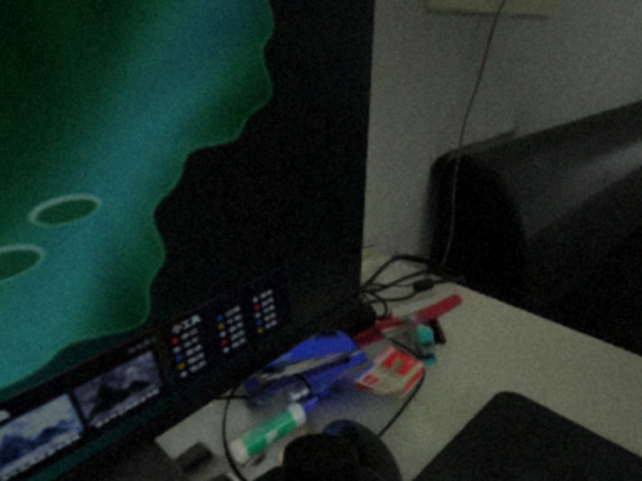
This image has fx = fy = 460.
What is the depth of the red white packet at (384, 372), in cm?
49.0
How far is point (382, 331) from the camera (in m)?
0.54
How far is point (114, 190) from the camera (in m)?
0.22
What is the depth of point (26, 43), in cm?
17.5
